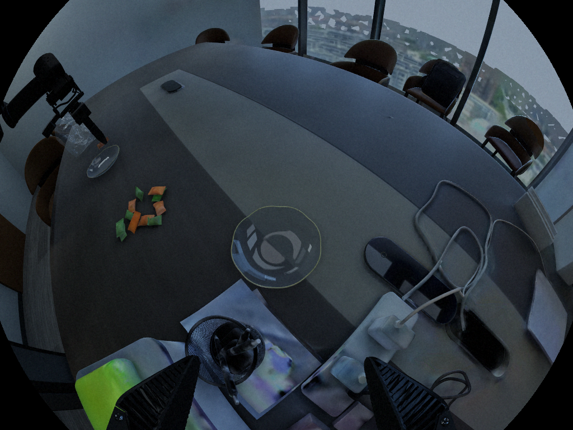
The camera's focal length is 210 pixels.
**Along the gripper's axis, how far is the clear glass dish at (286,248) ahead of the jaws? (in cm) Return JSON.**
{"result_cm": 24.6}

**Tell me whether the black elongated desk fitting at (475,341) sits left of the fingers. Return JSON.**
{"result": false}

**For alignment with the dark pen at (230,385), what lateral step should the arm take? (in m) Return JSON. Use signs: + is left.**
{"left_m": 0.057}

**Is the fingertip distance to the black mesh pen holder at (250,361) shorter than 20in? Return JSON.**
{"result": true}

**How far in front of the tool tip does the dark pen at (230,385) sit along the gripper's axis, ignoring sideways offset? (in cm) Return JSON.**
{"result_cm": 1.4}

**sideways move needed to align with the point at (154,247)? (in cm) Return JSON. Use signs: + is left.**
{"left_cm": 27.4}

